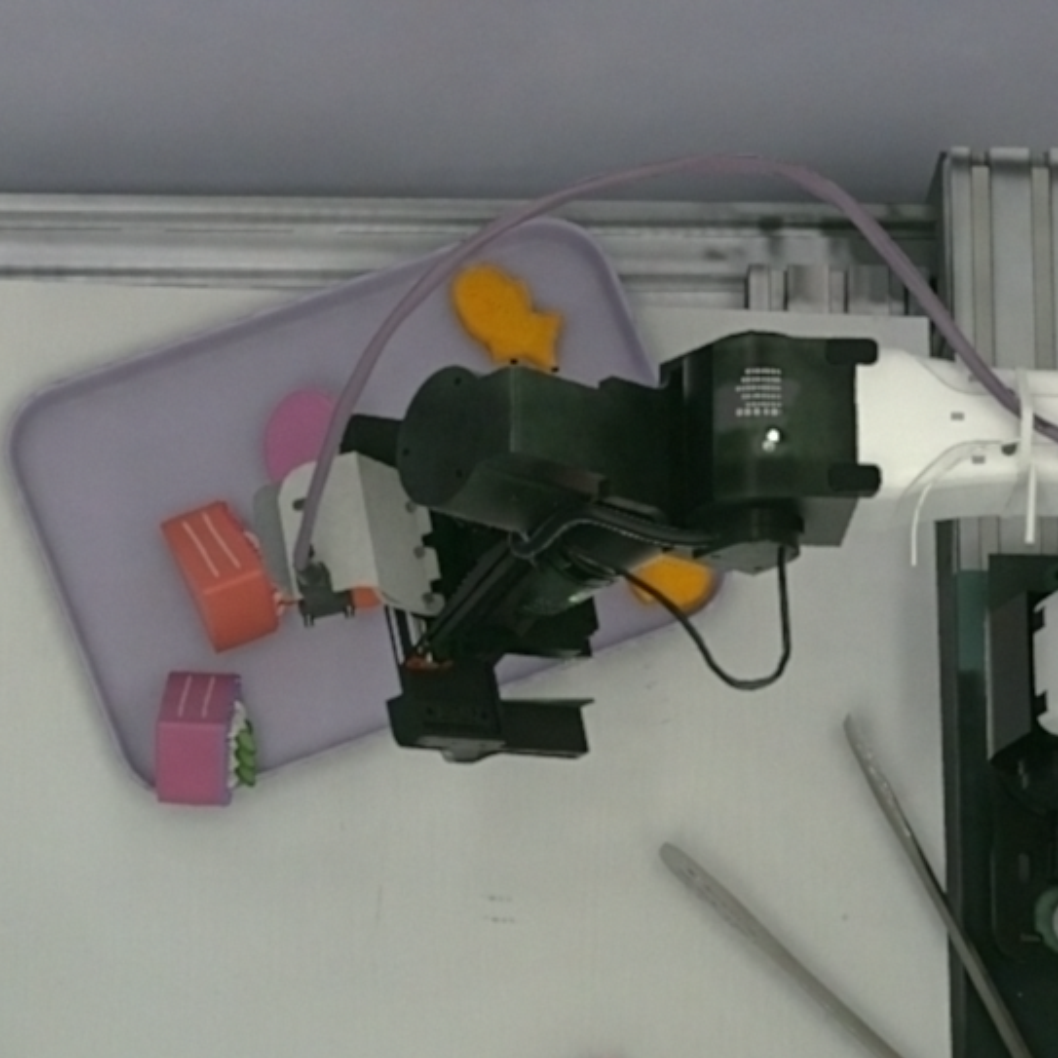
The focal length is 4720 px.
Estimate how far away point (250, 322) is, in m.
2.29
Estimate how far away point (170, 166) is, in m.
2.36
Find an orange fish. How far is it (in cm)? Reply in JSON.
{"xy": [491, 310], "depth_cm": 229.5}
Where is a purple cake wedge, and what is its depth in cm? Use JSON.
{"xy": [209, 764], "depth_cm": 219.0}
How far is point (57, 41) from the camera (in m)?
2.23
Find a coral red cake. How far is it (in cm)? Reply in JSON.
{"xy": [223, 583], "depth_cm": 221.4}
